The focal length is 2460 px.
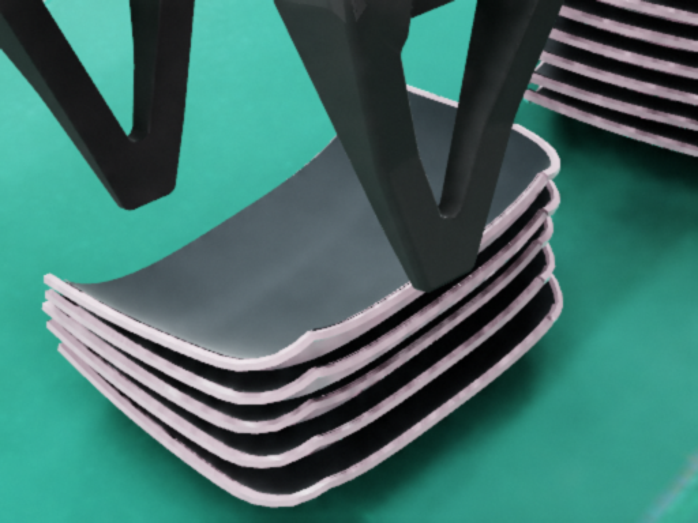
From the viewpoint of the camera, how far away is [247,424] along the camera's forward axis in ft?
1.638

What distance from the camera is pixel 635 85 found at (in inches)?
22.95

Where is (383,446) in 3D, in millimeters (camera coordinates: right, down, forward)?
(7, 40, 531)

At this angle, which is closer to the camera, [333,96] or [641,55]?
[333,96]

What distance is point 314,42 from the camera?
0.442m

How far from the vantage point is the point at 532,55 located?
0.475m

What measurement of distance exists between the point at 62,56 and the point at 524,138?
0.336 ft

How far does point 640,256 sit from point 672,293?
0.045 ft

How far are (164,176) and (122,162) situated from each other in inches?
0.50

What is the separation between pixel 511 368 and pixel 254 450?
7.5 cm

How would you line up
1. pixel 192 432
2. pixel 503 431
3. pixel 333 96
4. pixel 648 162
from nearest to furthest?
pixel 333 96 < pixel 192 432 < pixel 503 431 < pixel 648 162

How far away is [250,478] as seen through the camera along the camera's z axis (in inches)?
20.45

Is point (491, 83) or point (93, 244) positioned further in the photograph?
point (93, 244)

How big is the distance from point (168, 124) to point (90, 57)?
84mm

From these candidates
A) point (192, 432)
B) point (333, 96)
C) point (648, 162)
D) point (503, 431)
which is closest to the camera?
point (333, 96)

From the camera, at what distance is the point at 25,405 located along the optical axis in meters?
0.545

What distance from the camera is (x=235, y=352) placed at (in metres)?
0.505

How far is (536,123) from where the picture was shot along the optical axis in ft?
2.030

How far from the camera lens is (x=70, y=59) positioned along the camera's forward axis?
530 mm

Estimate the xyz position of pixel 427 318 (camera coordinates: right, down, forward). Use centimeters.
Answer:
(1.6, 1.2, 51.0)

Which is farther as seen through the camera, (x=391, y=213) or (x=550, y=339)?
(x=550, y=339)

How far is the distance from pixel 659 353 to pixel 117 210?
0.133 m

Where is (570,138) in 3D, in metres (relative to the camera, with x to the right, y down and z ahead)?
(0.056, -0.031, 0.616)
